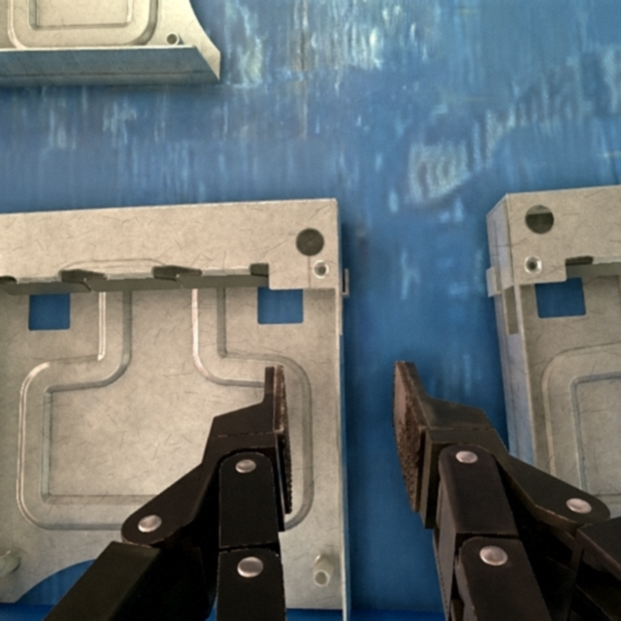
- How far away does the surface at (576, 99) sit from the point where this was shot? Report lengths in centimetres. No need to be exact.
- The surface at (576, 99) appears at a camera distance of 18 centimetres.
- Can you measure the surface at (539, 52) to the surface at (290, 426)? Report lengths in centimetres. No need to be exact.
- From the surface at (539, 52) to the surface at (290, 426) it is 14 centimetres.
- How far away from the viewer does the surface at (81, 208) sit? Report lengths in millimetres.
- The depth of the surface at (81, 208) is 190 millimetres.
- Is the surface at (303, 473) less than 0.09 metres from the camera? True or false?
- false
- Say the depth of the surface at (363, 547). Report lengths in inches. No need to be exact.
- From where the picture was taken, the surface at (363, 547) is about 7 inches away.
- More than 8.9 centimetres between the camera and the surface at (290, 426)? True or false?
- true
